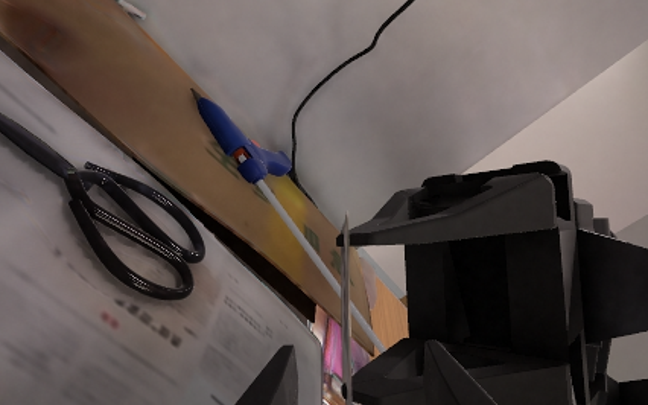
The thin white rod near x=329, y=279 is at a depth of 40.5 cm.
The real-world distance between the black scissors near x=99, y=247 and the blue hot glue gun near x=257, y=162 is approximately 20.7 cm.
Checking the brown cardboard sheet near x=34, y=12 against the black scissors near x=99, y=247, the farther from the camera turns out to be the brown cardboard sheet.
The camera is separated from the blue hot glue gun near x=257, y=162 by 42.0 cm.
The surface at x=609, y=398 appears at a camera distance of 43.2 cm.
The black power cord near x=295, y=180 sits 52.4 cm from the camera.
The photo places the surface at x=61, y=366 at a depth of 18.8 cm.
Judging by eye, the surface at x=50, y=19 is 32.8 cm from the camera.
